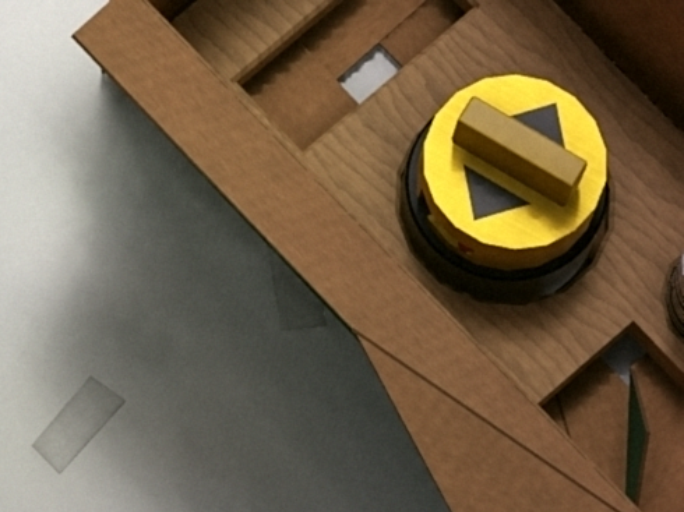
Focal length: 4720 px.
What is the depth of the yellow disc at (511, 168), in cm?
141.4
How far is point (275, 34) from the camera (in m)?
1.466
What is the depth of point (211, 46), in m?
1.465
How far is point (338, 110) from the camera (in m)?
1.475
